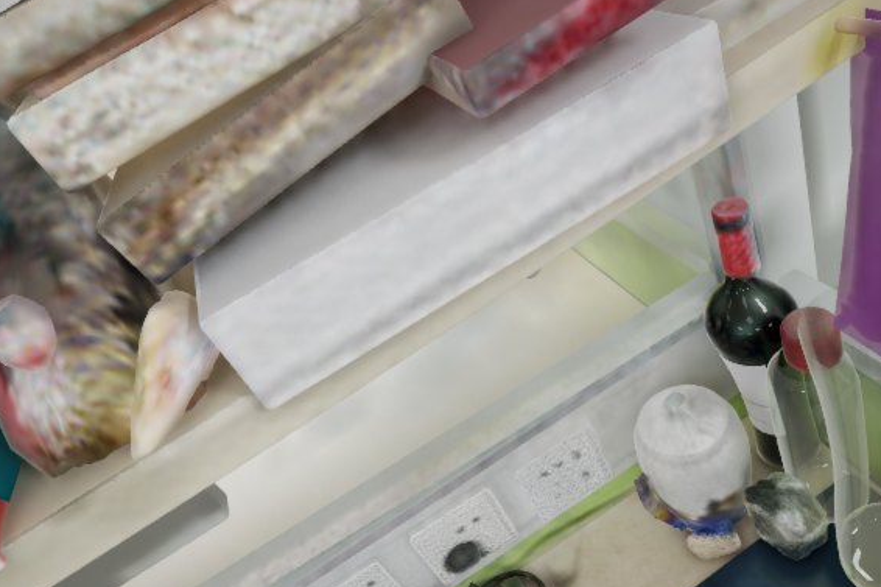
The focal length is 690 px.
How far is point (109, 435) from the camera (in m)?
0.226
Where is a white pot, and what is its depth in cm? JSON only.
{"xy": [716, 494], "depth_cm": 59.7}
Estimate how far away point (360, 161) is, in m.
0.248
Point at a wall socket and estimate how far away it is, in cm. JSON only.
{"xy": [438, 539], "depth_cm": 63.1}
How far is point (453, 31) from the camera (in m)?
0.223
